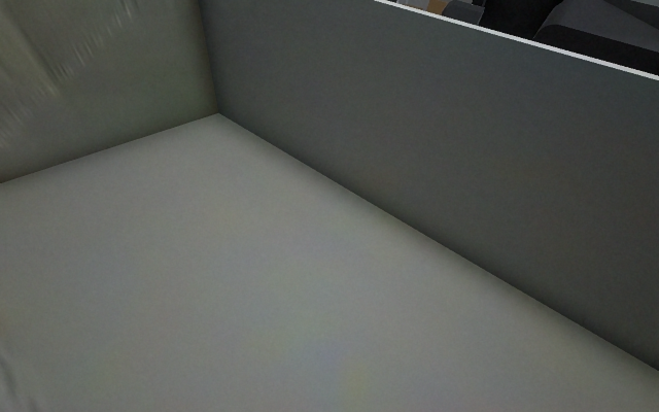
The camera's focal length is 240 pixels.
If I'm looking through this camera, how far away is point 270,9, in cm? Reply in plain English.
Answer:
Point 270,9 appears at a camera distance of 9.9 centimetres.
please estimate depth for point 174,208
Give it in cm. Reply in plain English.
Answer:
Along the camera's viewing axis, point 174,208 is 10.2 centimetres out.
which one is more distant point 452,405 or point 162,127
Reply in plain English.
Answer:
Seen from the camera, of point 452,405 and point 162,127 the further one is point 162,127.
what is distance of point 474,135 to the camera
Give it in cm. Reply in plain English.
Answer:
Along the camera's viewing axis, point 474,135 is 8.1 centimetres out.
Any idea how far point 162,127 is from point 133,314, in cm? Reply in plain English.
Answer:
Measured point to point, point 162,127 and point 133,314 are 10.7 centimetres apart.
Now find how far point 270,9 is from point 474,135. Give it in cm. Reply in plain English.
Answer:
distance from point 474,135 to point 270,9 is roughly 9.6 centimetres
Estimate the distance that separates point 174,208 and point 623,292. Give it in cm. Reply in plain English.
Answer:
Point 623,292 lies at a distance from point 174,208 of about 17.0 centimetres.
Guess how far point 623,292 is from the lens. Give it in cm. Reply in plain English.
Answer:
The z-distance from the camera to point 623,292 is 8.0 centimetres.
